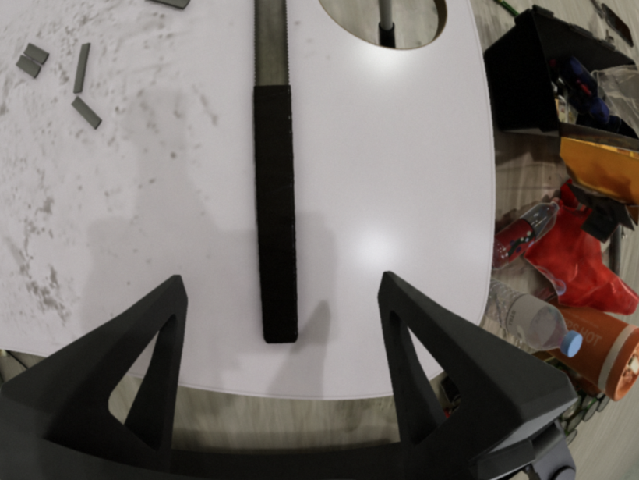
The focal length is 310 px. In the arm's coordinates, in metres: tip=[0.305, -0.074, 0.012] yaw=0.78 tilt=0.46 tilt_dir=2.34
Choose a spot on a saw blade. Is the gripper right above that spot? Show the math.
Saw blade: at (282, 230)
Going straight down, the gripper lands at: (281, 264)
Error right in the image ≈ 0.001 m
Error up in the image ≈ 0.016 m
Image right, in the arm's axes = (cos(yaw), sin(yaw)) = (cos(0.78), sin(0.78)) = (0.711, 0.703)
Image up, in the arm's axes = (-sin(yaw), cos(yaw)) = (-0.703, 0.711)
Move = error right × image right + error up × image up = 0.001 × (0.711, 0.703) + 0.016 × (-0.703, 0.711) = (-0.011, 0.012) m
Target = tip + move = (0.305, -0.074) + (-0.011, 0.012) = (0.294, -0.062) m
Length of the move = √((-0.011)² + 0.012²) = 0.016 m
Lined up (within 0.02 m)? 0.016 < 0.02, so yes
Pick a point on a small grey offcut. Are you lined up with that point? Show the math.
Small grey offcut: at (182, 4)
Going straight down, the gripper lands at: (281, 264)
Error right in the image ≈ -0.052 m
Error up in the image ≈ 0.142 m
Image right, in the arm's axes = (cos(yaw), sin(yaw)) = (cos(0.78), sin(0.78)) = (0.711, 0.703)
Image up, in the arm's axes = (-sin(yaw), cos(yaw)) = (-0.703, 0.711)
Move = error right × image right + error up × image up = -0.052 × (0.711, 0.703) + 0.142 × (-0.703, 0.711) = (-0.137, 0.064) m
Target = tip + move = (0.305, -0.074) + (-0.137, 0.064) = (0.168, -0.010) m
Length of the move = √((-0.137)² + 0.064²) = 0.151 m
Lined up (within 0.02 m)? 0.151 ≥ 0.02, so no
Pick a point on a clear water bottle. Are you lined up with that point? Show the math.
Clear water bottle: at (524, 313)
Going straight down, the gripper lands at: (281, 264)
Error right in the image ≈ 0.305 m
Error up in the image ≈ -0.111 m
Image right, in the arm's axes = (cos(yaw), sin(yaw)) = (cos(0.78), sin(0.78)) = (0.711, 0.703)
Image up, in the arm's axes = (-sin(yaw), cos(yaw)) = (-0.703, 0.711)
Move = error right × image right + error up × image up = 0.305 × (0.711, 0.703) + (-0.111) × (-0.703, 0.711) = (0.295, 0.135) m
Target = tip + move = (0.305, -0.074) + (0.295, 0.135) = (0.600, 0.061) m
Length of the move = √(0.295² + 0.135²) = 0.324 m
Lined up (within 0.02 m)? 0.324 ≥ 0.02, so no
